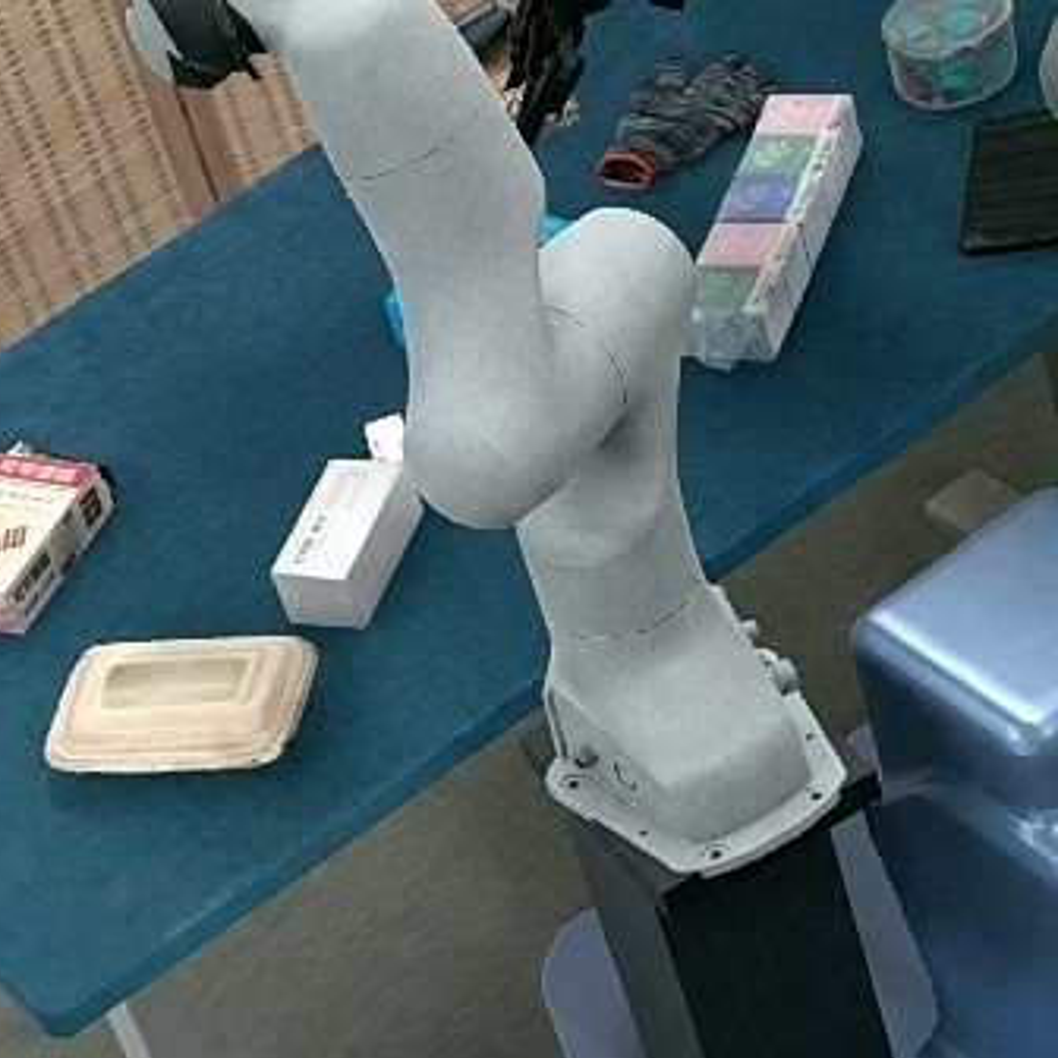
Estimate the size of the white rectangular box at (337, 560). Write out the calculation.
True span ≈ 14.1 cm
Endpoints: (307, 622), (387, 463)
Span in pixels = √((387 − 307)² + (622 − 463)²) = 178 px
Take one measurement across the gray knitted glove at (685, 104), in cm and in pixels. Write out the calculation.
True span ≈ 14.5 cm
Endpoints: (611, 147), (757, 63)
Span in pixels = √((757 − 611)² + (147 − 63)²) = 168 px
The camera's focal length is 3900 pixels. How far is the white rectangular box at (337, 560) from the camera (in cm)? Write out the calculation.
Distance = focal length × true span / span in pixels = 3900 × 14.1 / 178 = 308.9 cm
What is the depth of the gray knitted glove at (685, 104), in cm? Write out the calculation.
Distance = focal length × true span / span in pixels = 3900 × 14.5 / 168 = 336.6 cm
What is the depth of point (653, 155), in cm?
322.5
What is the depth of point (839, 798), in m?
2.634
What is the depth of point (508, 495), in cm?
245.1
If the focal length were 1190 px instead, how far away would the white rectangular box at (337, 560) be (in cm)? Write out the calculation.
Distance = focal length × true span / span in pixels = 1190 × 14.1 / 178 = 94.3 cm
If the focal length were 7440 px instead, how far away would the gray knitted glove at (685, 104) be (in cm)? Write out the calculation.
Distance = focal length × true span / span in pixels = 7440 × 14.5 / 168 = 642.1 cm
